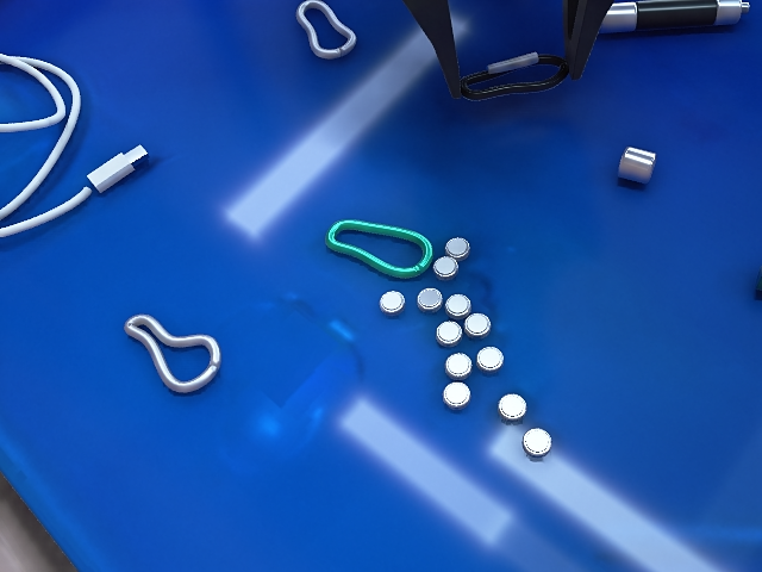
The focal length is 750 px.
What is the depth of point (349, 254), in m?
0.29
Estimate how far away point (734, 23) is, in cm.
32.4
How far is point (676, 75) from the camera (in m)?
0.32
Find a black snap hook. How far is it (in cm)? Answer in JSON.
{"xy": [533, 60], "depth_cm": 30.7}
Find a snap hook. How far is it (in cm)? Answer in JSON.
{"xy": [324, 6], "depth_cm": 36.7}
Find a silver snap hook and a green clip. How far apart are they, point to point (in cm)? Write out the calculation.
Silver snap hook: at (207, 340), depth ~ 28.0 cm
Green clip: at (338, 228), depth ~ 29.9 cm
Offset across the image ~ 6.5 cm
Depth offset = 29.9 - 28.0 = 1.9 cm
Distance = sqrt(offset across the image**2 + depth offset**2) = sqrt(6.5**2 + 1.9**2) = 6.8 cm
